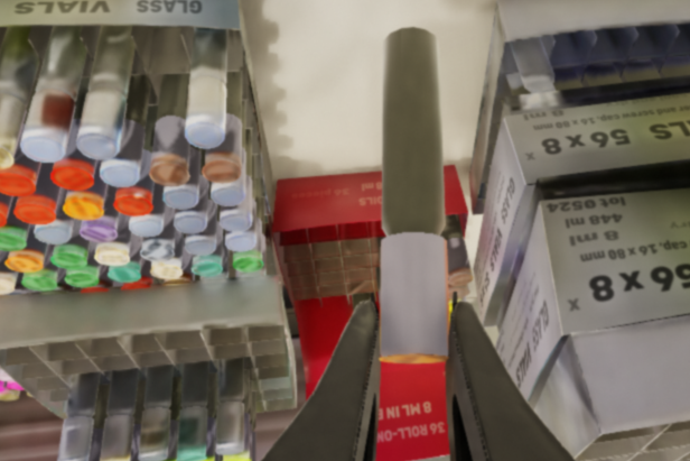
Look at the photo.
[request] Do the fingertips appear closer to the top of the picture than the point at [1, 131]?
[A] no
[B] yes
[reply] A
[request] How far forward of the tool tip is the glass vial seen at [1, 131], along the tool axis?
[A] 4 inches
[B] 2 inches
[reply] A
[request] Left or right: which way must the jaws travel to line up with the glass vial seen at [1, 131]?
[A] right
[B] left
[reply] B
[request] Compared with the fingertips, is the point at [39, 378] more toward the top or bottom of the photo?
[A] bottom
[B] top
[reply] A
